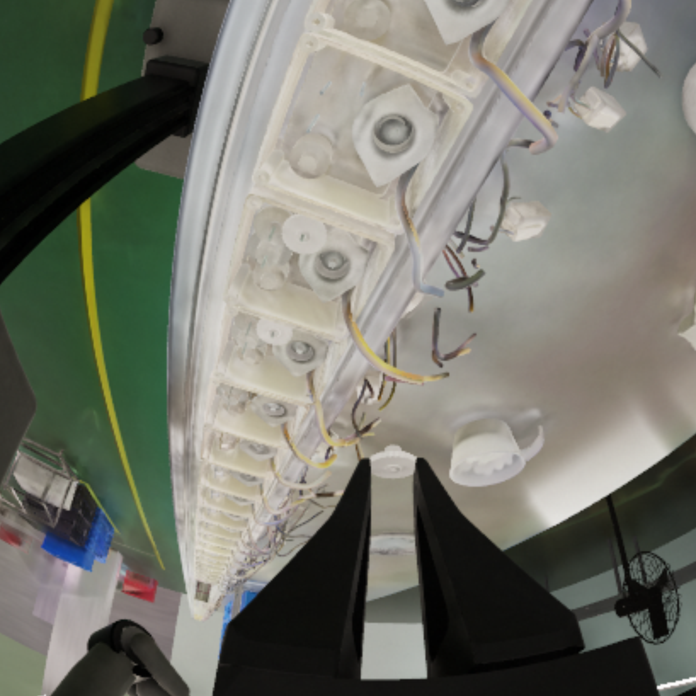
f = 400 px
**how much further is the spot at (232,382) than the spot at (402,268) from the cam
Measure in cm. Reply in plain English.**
It's 2.8 centimetres deeper.

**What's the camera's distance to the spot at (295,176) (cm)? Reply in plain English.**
Depth: 12.6 centimetres.

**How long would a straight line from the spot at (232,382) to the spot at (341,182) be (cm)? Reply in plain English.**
Best guess: 10.7 centimetres.

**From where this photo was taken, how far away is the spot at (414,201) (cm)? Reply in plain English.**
Maybe 12.0 centimetres.

